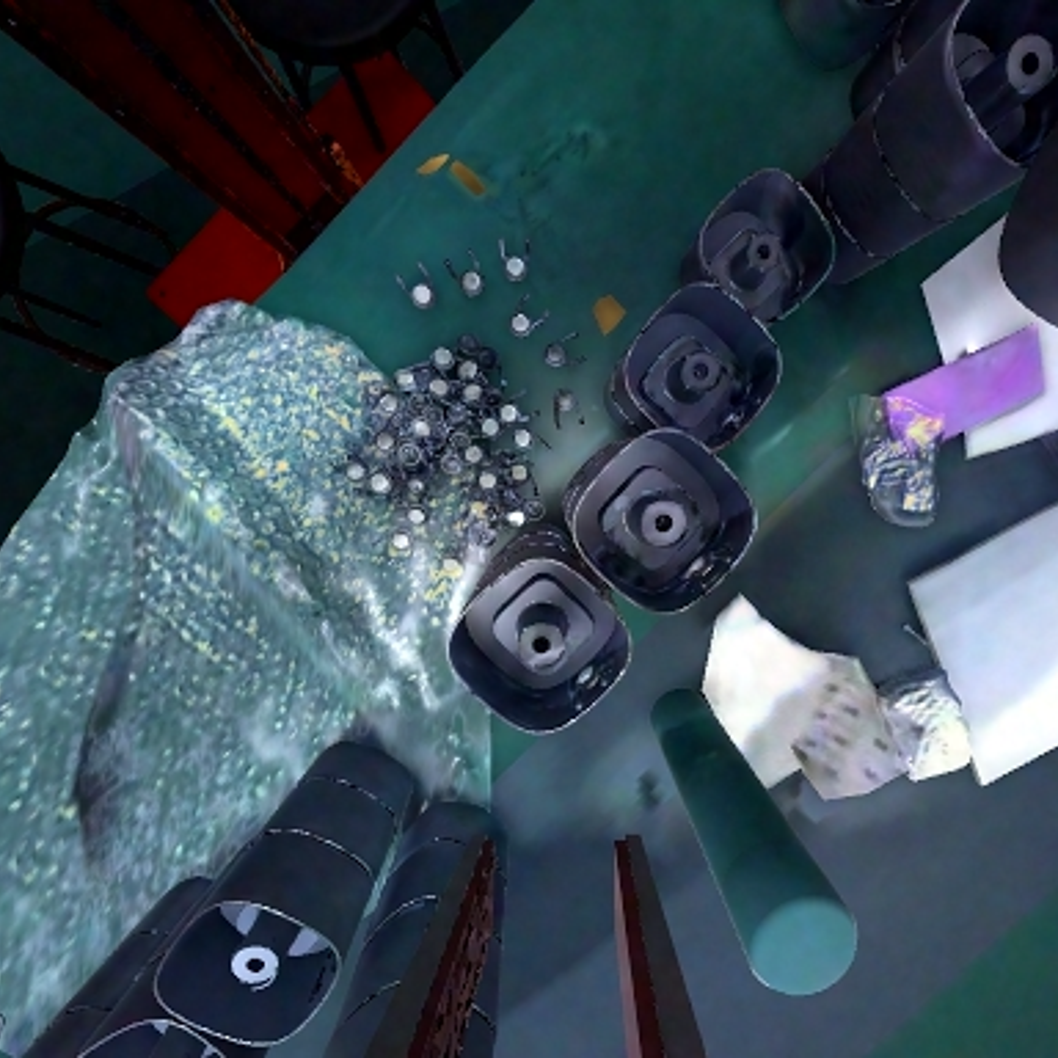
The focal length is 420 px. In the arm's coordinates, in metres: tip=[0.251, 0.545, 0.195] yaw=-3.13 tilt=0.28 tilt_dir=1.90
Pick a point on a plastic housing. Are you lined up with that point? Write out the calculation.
Plastic housing: at (714, 500)
Where the gripper would land: (549, 660)
Offset right in the picture: about 0.099 m
Offset up in the picture: about 0.078 m
Picture right, in the arm's axes = (cos(yaw), sin(yaw)) = (cos(-3.13), sin(-3.13)) = (-1.000, -0.012)
Picture up, in the arm's axes = (-sin(yaw), cos(yaw)) = (0.012, -1.000)
Move = offset right * picture right + offset up * picture up = 0.099 * (-1.000, -0.012) + 0.078 * (0.012, -1.000) = (-0.098, -0.079) m
Goal = tip + move = (0.251, 0.545) + (-0.098, -0.079) = (0.153, 0.466) m
Distance to move = sqrt((-0.098)^2 + (-0.079)^2) = 0.126 m
Lined up (within 0.02 m)? 0.126 >= 0.02, so no
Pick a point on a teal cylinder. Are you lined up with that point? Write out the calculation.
Teal cylinder: at (794, 935)
Where the gripper would land: (549, 660)
Offset right in the picture: about 0.106 m
Offset up in the picture: about -0.107 m
Picture right, in the arm's axes = (cos(yaw), sin(yaw)) = (cos(-3.13), sin(-3.13)) = (-1.000, -0.012)
Picture up, in the arm's axes = (-sin(yaw), cos(yaw)) = (0.012, -1.000)
Move = offset right * picture right + offset up * picture up = 0.106 * (-1.000, -0.012) + (-0.107) * (0.012, -1.000) = (-0.107, 0.106) m
Goal = tip + move = (0.251, 0.545) + (-0.107, 0.106) = (0.144, 0.651) m
Distance to move = sqrt((-0.107)^2 + 0.106^2) = 0.151 m
Lined up (within 0.02 m)? 0.151 >= 0.02, so no
